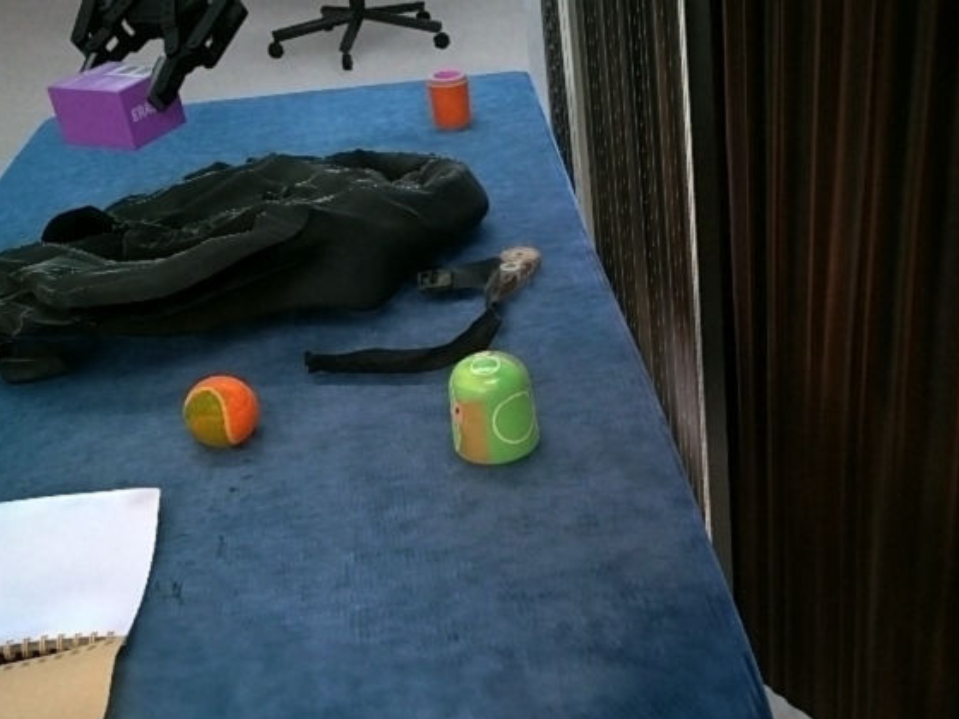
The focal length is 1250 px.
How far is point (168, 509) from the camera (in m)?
0.78
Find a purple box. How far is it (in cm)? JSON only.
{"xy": [84, 96], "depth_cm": 91.1}
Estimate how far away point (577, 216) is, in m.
1.16
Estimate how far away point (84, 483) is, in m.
0.81
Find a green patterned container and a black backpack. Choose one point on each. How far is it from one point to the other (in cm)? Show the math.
Green patterned container: at (507, 427), depth ≈ 79.3 cm
Black backpack: at (358, 250), depth ≈ 96.8 cm
Offset across the image ≈ 18.9 cm
Depth offset = 96.8 - 79.3 = 17.5 cm
Total distance = sqrt(offset across the image^2 + depth offset^2) = sqrt(18.9^2 + 17.5^2) = 25.8 cm
